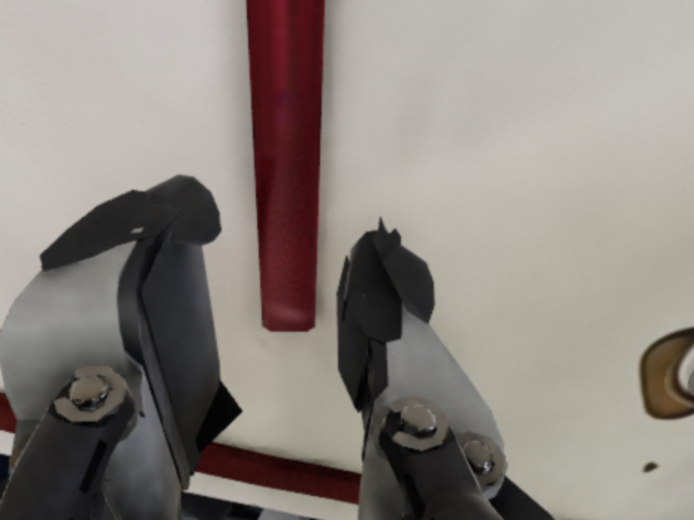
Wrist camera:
[request] Teleop check — nudging the hand 0.3 in forward, would it still be short of the spot at (x=268, y=251)?
[reply] Yep
[request] camera to the spot at (x=280, y=9) distance pls
Give it in inches. Tell me briefly.
[reply] The camera is 4.5 in from the spot at (x=280, y=9).
[request] Verify: TCP axis passes within 0.7 in of the spot at (x=280, y=9).
[reply] Nope
[request] What distance separates the spot at (x=307, y=236) from the camera? Give it in inches. Tell me briefly.
[reply] I'd estimate 5.9 in.
[request] How far left/right must the TCP travel to sit in line with the spot at (x=307, y=236)? Give it in inches. Tell me briefly.
[reply] Best guess: 0.2 in to the right.
